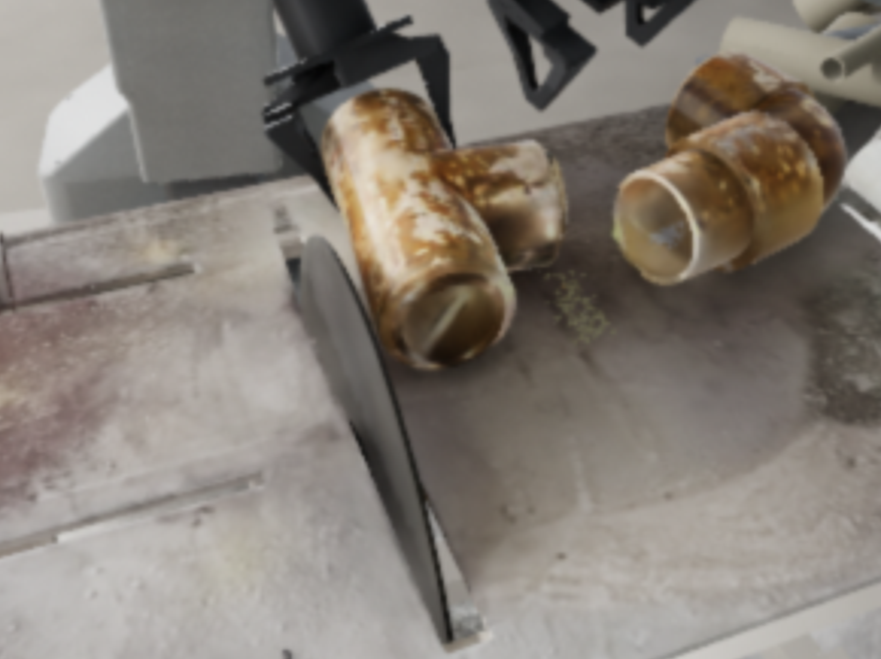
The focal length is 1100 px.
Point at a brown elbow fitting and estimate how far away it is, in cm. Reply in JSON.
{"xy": [712, 214], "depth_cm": 66.6}
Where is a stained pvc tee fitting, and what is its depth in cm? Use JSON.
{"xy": [469, 226], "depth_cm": 63.6}
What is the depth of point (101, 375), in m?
0.647
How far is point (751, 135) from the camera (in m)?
0.696
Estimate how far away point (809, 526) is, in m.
0.562
